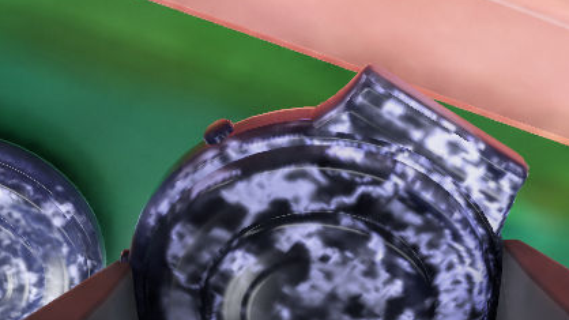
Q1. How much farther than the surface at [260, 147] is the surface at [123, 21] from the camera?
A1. 4.9 cm

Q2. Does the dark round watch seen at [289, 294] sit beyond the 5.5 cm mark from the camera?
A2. yep

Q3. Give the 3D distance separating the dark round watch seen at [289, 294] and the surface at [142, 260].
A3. 1.9 cm

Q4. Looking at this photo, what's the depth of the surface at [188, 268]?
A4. 11.0 cm

